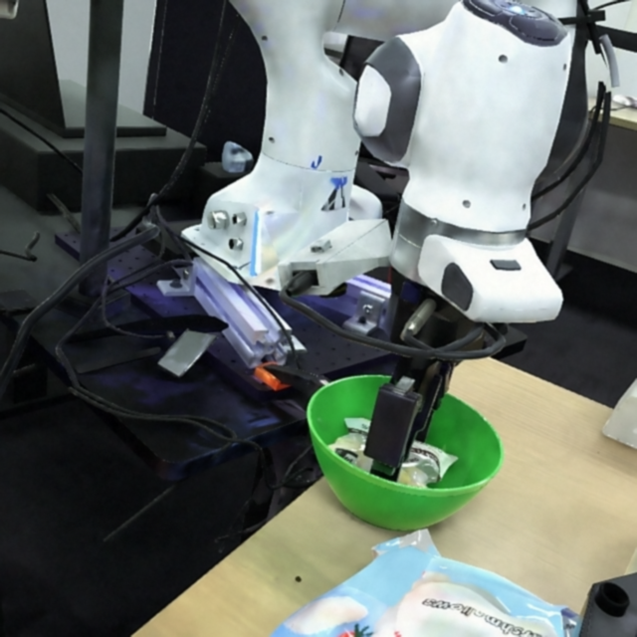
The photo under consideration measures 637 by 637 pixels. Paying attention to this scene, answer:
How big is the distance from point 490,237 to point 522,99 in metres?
0.087

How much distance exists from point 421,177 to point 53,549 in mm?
1288

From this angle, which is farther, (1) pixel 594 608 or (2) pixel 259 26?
(2) pixel 259 26

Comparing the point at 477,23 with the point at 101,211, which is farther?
the point at 101,211

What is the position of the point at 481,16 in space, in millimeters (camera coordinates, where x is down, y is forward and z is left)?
(-180, 453, -97)

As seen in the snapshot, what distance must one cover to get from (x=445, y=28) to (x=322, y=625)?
0.368m

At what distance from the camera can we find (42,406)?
1.798 meters

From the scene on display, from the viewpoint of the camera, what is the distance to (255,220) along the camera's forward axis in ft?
2.781

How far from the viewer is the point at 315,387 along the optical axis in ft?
2.431

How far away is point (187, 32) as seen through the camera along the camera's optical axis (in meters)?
2.114

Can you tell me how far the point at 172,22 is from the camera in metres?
2.090

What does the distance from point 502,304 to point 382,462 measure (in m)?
0.151

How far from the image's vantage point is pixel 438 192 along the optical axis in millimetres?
486

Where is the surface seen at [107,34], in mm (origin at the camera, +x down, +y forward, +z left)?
(-278, 744, 206)

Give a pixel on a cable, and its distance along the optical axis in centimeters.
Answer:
[139, 279], 83.3 centimeters

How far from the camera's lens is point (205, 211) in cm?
94.9

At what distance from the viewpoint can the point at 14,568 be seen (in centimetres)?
144.3

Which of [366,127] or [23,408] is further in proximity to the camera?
[23,408]
